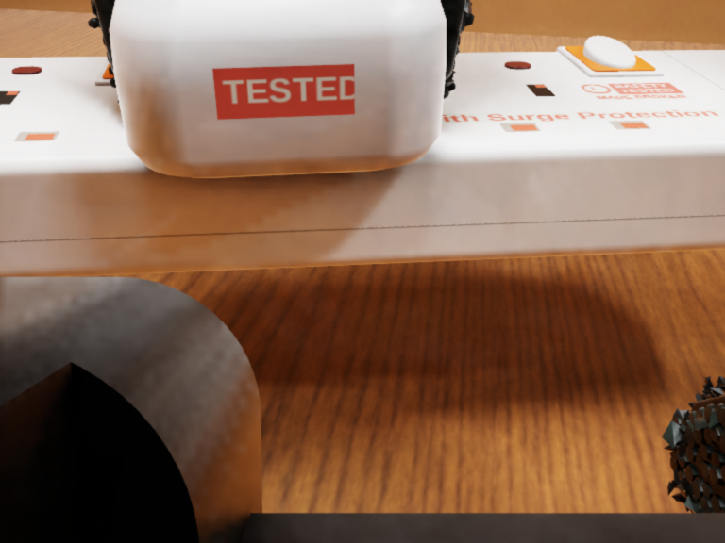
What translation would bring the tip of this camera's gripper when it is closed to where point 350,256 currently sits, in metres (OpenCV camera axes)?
(0.001, -0.028, 0.035)

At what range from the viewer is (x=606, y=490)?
160 mm

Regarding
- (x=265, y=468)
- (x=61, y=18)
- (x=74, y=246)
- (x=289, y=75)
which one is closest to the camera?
(x=289, y=75)

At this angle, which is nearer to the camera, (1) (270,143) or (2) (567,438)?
(1) (270,143)

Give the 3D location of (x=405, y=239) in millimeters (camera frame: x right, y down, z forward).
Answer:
(8, -6, 147)

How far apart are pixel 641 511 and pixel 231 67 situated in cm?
11.4

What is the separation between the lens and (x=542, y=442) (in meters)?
0.173

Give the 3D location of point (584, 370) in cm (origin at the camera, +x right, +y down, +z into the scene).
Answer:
(5.6, 2.5, 19.8)

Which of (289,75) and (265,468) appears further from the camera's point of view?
(265,468)

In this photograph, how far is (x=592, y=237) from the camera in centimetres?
15.1

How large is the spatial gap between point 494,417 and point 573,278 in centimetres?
7.5

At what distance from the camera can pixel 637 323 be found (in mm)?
218

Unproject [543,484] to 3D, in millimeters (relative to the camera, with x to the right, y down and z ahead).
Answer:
(37, 43, 162)

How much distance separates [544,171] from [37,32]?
0.493 meters

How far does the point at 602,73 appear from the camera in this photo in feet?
0.578

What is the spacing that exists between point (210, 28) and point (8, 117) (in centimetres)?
5.8

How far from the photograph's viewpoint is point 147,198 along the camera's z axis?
0.447ft

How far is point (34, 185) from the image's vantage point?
0.435 ft

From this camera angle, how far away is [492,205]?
145 mm

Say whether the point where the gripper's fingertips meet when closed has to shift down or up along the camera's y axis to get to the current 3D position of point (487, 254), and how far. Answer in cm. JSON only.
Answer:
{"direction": "up", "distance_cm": 2.9}

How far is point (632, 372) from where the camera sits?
0.647 feet

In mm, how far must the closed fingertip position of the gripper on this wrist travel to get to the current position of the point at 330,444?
61

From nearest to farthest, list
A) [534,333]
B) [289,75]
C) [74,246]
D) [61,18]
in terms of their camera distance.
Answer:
[289,75] → [74,246] → [534,333] → [61,18]

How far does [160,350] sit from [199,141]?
0.095 metres

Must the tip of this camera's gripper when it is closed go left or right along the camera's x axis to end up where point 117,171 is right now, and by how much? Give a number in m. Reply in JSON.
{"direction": "left", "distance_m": 0.038}

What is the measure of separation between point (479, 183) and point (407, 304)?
0.086 m

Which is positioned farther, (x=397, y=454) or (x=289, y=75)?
(x=397, y=454)
